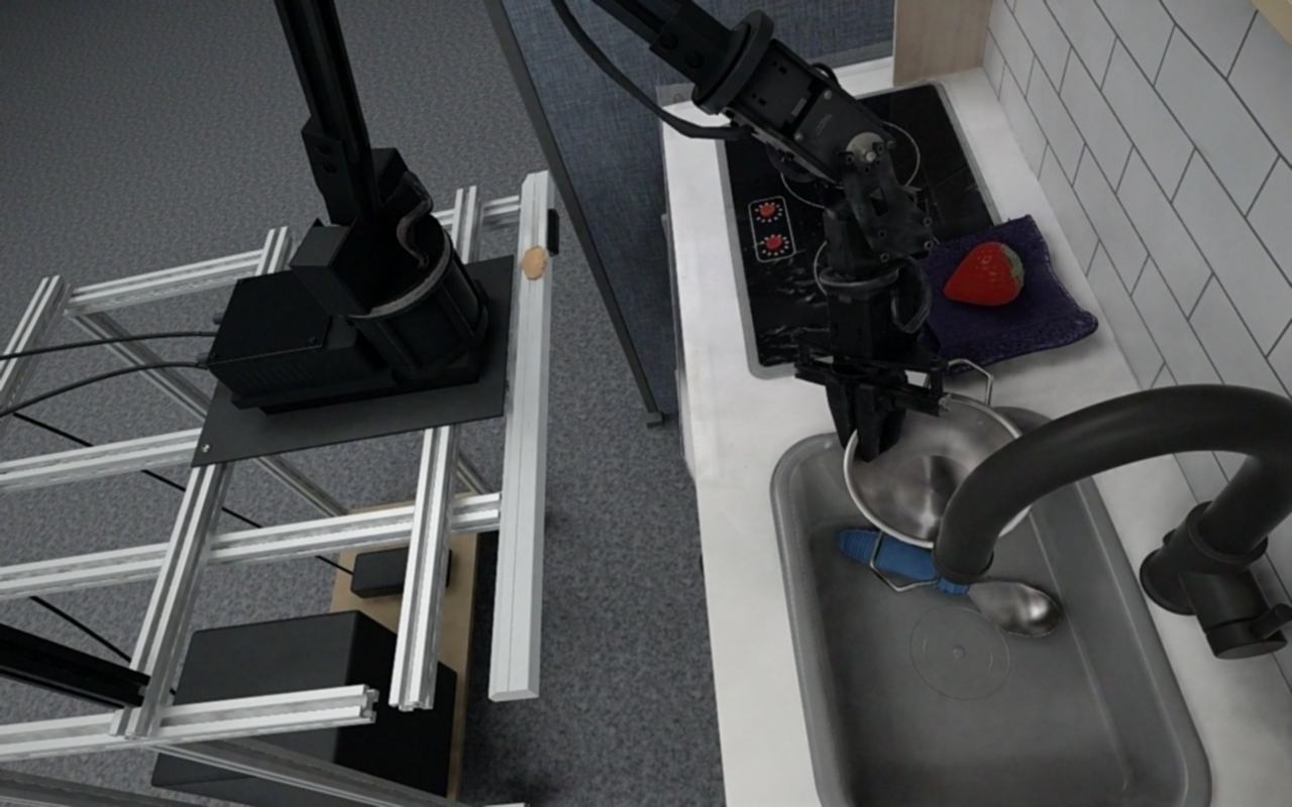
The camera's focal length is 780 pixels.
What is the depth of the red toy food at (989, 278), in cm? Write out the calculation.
Actual span ≈ 4.0 cm
Endpoints: (972, 303), (1009, 249)
Span in the image = √((1009 − 972)² + (303 − 249)²) = 65 px
Distance from the camera = focal length × actual span ÷ span in the image = 780 × 4.0 ÷ 65 = 48.0 cm
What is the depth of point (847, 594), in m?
0.511
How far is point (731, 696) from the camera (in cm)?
43.1
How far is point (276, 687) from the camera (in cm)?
81.4
